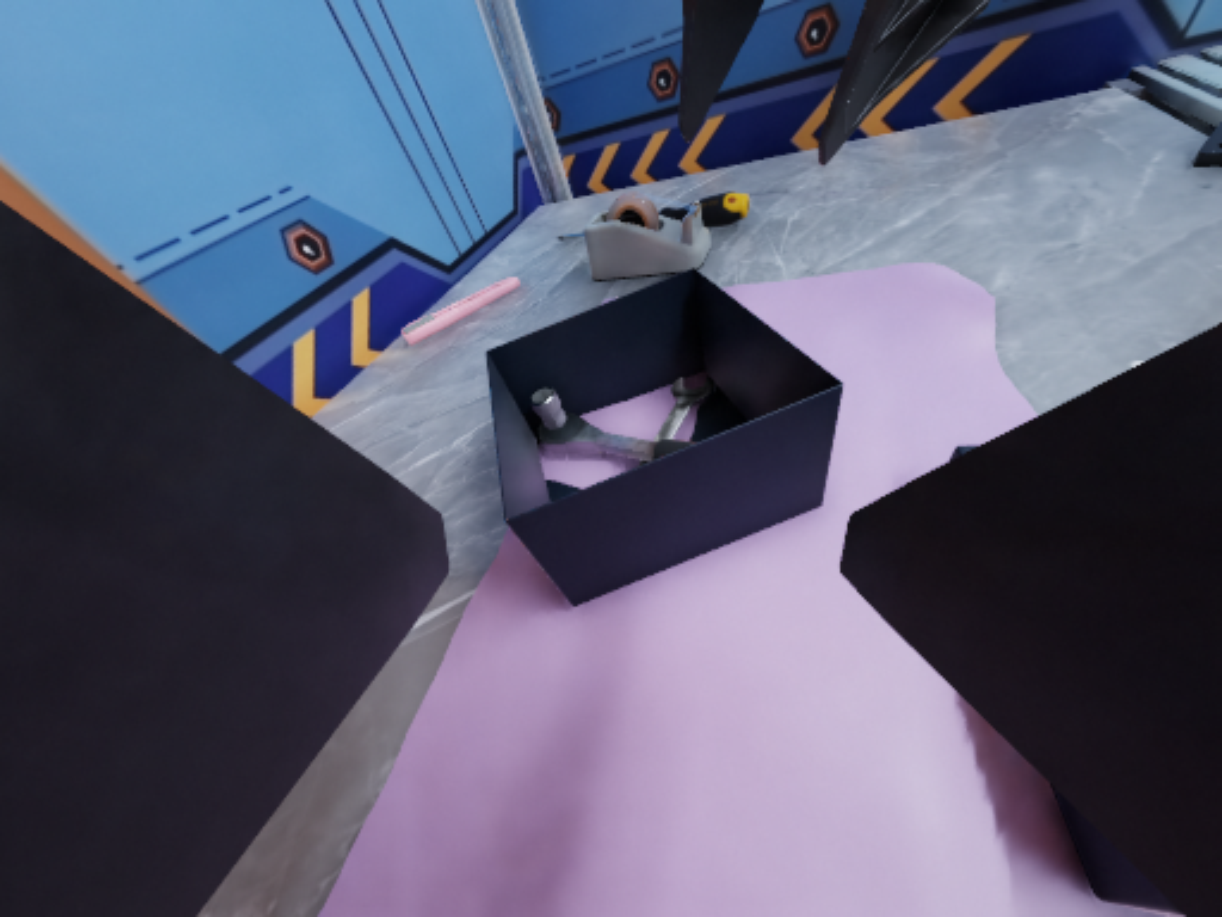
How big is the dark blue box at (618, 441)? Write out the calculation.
Physical span ≈ 13.1 cm
Opposite edges: (501, 490), (815, 362)
Span in pixels = sqrt((815 - 501)^2 + (490 - 362)^2) = 339 px
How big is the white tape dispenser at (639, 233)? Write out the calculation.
Physical span ≈ 11.7 cm
Opposite edges: (585, 239), (706, 227)
Span in pixels = sqrt((706 - 585)^2 + (239 - 227)^2) = 122 px
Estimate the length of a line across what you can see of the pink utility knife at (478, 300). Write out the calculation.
Physical span ≈ 14.1 cm
Opposite edges: (406, 337), (519, 280)
Span in pixels = sqrt((519 - 406)^2 + (337 - 280)^2) = 127 px
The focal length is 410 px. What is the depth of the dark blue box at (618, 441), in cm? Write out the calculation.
Depth = focal length * physical span / span in pixels = 410 * 13.1 / 339 = 15.8 cm
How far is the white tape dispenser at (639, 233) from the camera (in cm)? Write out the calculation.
Depth = focal length * physical span / span in pixels = 410 * 11.7 / 122 = 39.3 cm
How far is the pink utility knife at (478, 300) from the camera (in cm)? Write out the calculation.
Depth = focal length * physical span / span in pixels = 410 * 14.1 / 127 = 45.5 cm
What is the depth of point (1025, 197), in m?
0.326
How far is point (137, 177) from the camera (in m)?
0.299
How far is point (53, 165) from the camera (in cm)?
26.6
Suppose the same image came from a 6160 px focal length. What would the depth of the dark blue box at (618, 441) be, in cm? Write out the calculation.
Depth = focal length * physical span / span in pixels = 6160 * 13.1 / 339 = 238.0 cm
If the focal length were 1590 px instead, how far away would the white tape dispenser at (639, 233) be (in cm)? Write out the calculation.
Depth = focal length * physical span / span in pixels = 1590 * 11.7 / 122 = 152.5 cm
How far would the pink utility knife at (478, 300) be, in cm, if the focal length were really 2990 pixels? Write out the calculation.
Depth = focal length * physical span / span in pixels = 2990 * 14.1 / 127 = 332.0 cm
